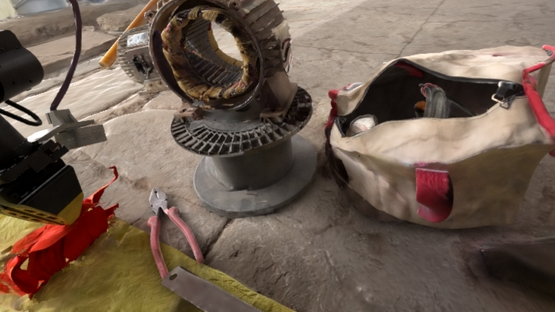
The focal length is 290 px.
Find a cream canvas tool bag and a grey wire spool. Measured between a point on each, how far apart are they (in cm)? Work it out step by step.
Cream canvas tool bag: at (444, 162), depth ~ 29.7 cm
Grey wire spool: at (281, 160), depth ~ 51.6 cm
Gap across the image ~ 18.1 cm
Depth gap = 51.6 - 29.7 = 21.9 cm
Distance = sqrt(gap across the image**2 + depth gap**2) = sqrt(18.1**2 + 21.9**2) = 28.4 cm
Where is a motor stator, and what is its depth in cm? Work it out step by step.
Position in the image: (183, 45)
Edge pixels: (151, 57), (290, 44)
Apparent size = sqrt((290 - 151)**2 + (57 - 44)**2) = 140 px
Physical size ~ 20.6 cm
Depth = focal length * physical size / apparent size = 290 * 20.6 / 140 = 42.7 cm
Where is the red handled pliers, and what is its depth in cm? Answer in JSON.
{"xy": [158, 202], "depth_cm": 51.4}
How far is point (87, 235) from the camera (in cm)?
43.1
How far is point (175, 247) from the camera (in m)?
0.444
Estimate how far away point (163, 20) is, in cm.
41.0
